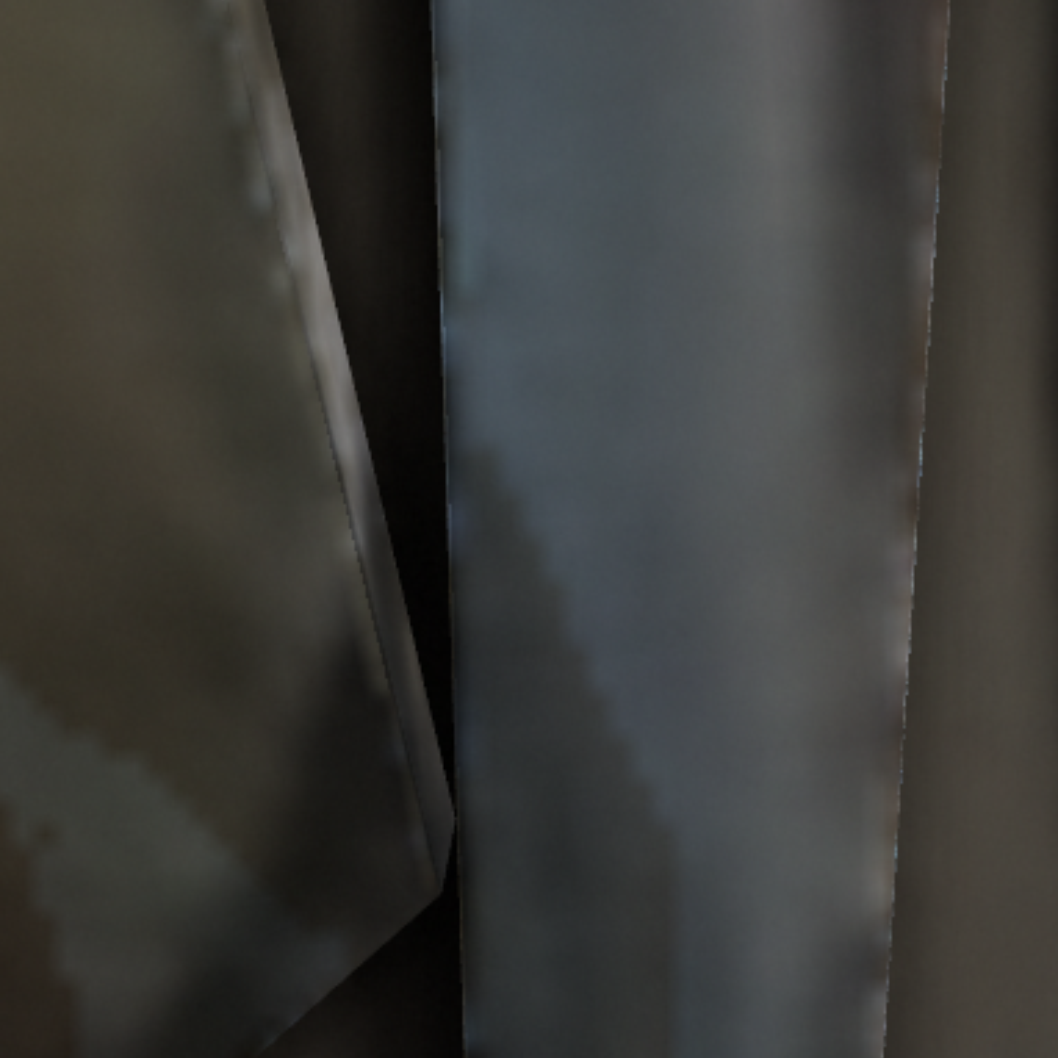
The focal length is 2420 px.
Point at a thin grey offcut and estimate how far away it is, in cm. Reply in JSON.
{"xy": [754, 29], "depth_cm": 8.2}
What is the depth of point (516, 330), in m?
0.087
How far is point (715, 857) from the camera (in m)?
0.097
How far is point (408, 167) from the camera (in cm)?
9.5
